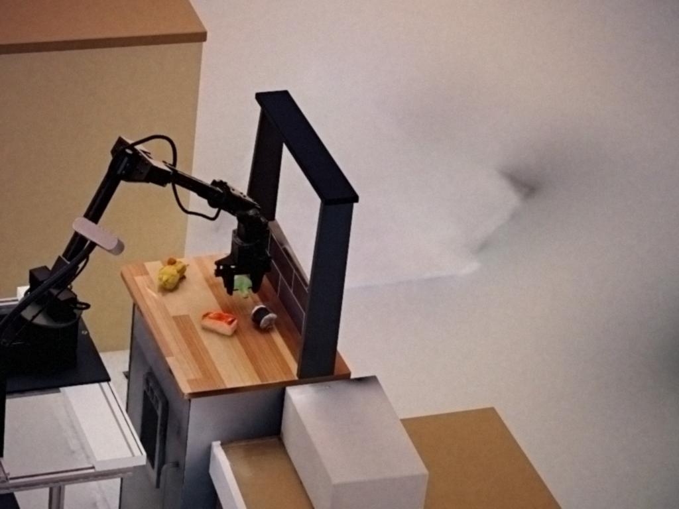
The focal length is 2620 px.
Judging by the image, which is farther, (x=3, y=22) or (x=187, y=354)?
(x=3, y=22)

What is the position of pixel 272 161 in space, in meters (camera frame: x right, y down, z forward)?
(-0.115, -0.160, 4.490)

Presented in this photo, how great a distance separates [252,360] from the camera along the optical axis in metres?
4.37

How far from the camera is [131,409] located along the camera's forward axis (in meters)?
4.65

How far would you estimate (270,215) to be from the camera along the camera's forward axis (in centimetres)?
455.4

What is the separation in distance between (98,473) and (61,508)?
3.19 inches

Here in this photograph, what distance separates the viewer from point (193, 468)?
14.365 ft

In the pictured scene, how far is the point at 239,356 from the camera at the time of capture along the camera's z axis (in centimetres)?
437.3

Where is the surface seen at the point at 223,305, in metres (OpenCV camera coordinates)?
(-0.199, 0.087, 4.499)

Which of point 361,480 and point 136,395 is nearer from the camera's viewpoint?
point 361,480

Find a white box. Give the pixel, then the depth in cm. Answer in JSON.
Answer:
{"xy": [351, 458], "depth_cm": 419.1}

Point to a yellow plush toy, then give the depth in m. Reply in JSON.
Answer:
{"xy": [177, 266], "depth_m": 4.520}

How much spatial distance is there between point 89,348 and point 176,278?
26.1 centimetres

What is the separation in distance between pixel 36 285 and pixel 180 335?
29.5 centimetres

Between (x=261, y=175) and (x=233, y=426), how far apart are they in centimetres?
44.7

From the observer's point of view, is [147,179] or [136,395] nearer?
[147,179]

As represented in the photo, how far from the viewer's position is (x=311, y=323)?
4.28 meters

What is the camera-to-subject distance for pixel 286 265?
176.28 inches

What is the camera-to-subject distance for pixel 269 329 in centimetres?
445.0
